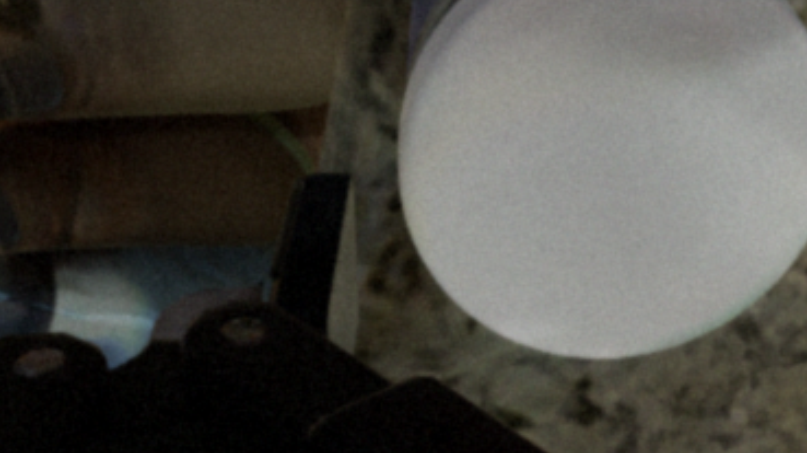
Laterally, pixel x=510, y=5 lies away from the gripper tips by 23 mm left.
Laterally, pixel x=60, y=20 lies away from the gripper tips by 205 mm left.
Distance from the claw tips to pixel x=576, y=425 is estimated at 141 mm.
